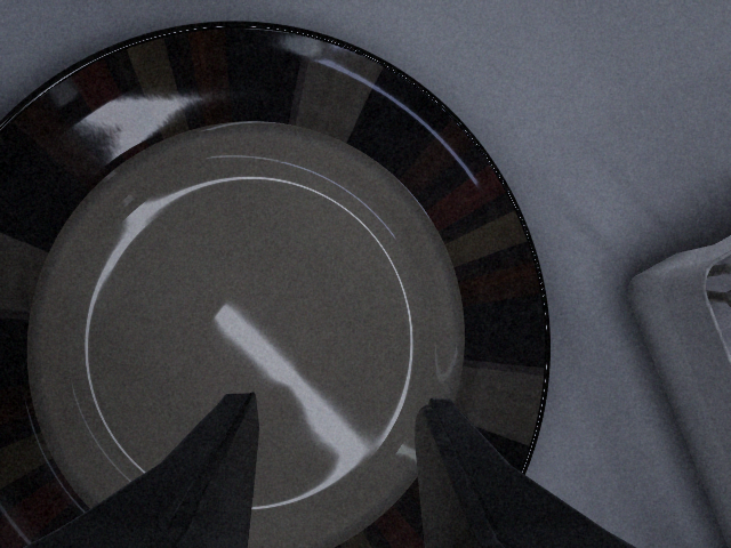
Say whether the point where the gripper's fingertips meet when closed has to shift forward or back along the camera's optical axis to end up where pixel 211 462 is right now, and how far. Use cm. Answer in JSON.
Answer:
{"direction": "back", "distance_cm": 3.4}

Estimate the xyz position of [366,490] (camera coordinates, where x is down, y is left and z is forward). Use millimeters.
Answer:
(83, 0, 307)

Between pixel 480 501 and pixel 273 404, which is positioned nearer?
pixel 480 501

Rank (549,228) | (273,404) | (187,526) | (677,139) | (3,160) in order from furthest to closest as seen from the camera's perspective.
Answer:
(677,139) → (549,228) → (273,404) → (3,160) → (187,526)

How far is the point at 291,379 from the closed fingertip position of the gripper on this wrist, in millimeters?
159

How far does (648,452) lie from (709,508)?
0.045m

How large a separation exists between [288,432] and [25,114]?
143 millimetres

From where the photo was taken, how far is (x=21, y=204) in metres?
0.259

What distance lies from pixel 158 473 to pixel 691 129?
0.352 m

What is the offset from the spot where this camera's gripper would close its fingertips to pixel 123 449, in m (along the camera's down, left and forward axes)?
(0.039, 0.079, 0.132)

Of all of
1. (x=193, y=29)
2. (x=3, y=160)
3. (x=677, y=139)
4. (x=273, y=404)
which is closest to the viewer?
(x=3, y=160)

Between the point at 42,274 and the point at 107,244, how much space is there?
0.025 m

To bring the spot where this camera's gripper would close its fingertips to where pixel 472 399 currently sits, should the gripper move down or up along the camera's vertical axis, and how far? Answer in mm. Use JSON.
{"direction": "down", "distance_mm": 28}

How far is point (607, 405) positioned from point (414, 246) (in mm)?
122

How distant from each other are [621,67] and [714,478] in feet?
0.640

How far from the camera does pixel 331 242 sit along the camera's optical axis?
0.312 meters

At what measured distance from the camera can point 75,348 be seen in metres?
0.274

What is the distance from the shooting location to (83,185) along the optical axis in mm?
270

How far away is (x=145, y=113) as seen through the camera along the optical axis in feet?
0.906

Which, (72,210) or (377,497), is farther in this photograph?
(377,497)

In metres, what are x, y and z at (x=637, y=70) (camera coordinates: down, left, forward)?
(-0.097, -0.129, 0.381)

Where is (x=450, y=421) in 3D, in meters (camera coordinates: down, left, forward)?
(0.024, -0.014, 0.131)

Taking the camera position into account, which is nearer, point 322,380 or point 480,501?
point 480,501

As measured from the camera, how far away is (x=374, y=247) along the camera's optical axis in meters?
0.318

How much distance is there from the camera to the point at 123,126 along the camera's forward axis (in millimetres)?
273

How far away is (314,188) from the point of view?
0.310 m

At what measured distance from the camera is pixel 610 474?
360 mm
